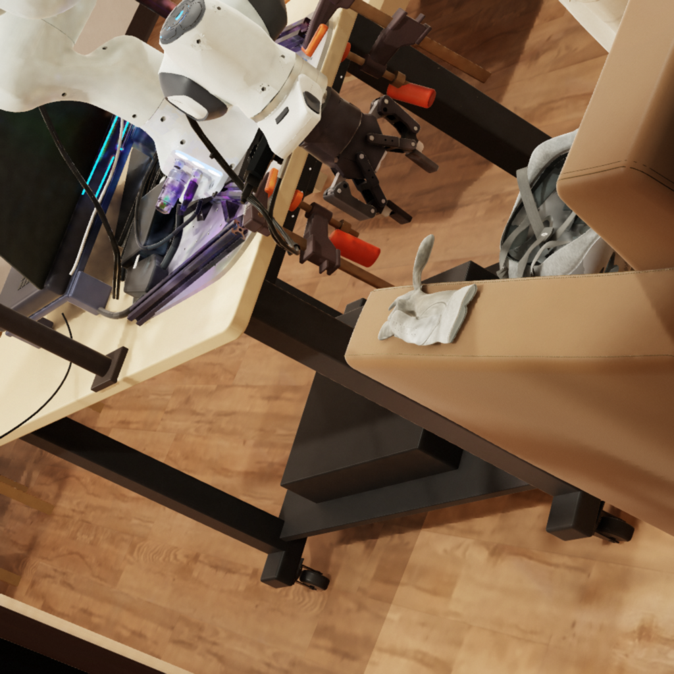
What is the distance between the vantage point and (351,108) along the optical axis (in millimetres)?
1767

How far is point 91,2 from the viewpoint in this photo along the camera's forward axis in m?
2.197

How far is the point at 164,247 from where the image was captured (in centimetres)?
244.2

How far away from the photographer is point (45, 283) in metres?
2.624

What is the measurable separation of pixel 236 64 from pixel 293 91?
69 mm

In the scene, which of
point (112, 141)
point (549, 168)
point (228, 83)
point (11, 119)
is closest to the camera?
point (228, 83)

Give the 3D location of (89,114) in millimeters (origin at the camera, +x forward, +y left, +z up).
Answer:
(2706, 424, 381)

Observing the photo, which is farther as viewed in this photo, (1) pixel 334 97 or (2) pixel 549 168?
(2) pixel 549 168

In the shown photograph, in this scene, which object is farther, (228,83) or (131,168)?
(131,168)

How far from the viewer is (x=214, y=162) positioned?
227.9 centimetres

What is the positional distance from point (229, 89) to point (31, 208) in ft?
3.147

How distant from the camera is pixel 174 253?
240.6cm

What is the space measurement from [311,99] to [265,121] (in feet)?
0.198

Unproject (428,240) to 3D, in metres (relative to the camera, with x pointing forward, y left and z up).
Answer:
(1.911, -0.110, 0.117)

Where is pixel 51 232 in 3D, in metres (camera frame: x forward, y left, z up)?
(2.639, 0.477, 0.174)

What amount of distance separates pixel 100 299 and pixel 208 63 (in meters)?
1.009

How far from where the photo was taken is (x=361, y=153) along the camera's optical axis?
70.31 inches

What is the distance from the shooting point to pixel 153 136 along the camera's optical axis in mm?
2291

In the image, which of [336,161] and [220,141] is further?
[220,141]

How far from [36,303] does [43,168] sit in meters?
0.235

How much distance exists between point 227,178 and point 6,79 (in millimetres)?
344

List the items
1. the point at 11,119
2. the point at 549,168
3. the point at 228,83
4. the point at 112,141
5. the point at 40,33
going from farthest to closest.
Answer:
the point at 112,141 → the point at 11,119 → the point at 40,33 → the point at 549,168 → the point at 228,83

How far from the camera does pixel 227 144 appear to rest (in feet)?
7.447
